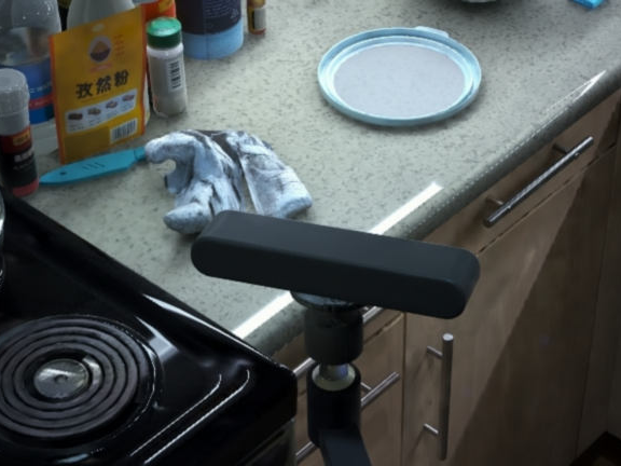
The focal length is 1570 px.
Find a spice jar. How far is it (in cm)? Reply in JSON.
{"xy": [171, 68], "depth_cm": 174.3}
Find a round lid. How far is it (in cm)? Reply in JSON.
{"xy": [405, 67], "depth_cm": 184.1}
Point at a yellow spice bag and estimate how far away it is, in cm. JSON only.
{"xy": [81, 93], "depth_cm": 168.0}
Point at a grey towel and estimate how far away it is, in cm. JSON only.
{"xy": [209, 182], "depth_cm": 164.6}
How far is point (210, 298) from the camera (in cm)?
155.2
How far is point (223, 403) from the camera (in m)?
1.354
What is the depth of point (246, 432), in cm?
134.9
